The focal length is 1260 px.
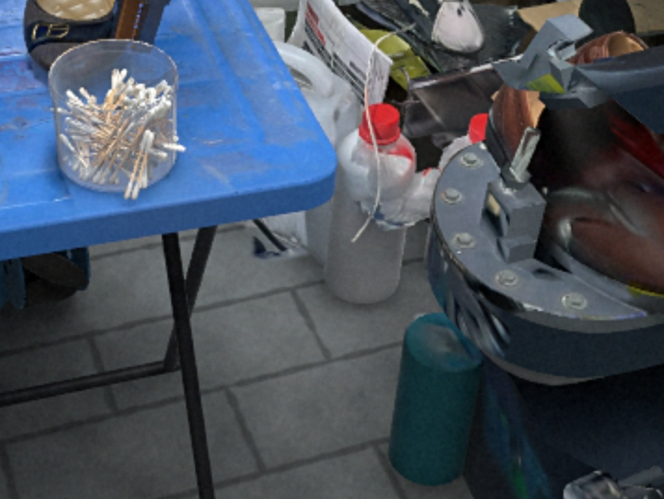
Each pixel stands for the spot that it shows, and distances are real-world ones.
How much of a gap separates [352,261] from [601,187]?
522 millimetres

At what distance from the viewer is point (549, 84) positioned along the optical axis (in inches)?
37.16

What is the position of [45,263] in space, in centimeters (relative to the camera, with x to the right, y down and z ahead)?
(-31.7, 1.5, 138.5)

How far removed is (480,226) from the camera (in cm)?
107.4

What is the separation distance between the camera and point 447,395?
1.27 metres

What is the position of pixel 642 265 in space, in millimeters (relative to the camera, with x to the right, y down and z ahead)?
(245, 12, 1008)

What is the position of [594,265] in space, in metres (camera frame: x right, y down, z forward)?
(0.211, 0.012, 1.025)

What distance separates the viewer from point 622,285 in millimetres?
1014

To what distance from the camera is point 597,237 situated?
1.02 meters

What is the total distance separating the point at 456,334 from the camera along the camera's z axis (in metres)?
1.28

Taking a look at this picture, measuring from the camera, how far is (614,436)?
3.801 ft

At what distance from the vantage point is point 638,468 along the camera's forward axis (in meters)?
1.13

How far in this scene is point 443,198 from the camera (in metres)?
1.10
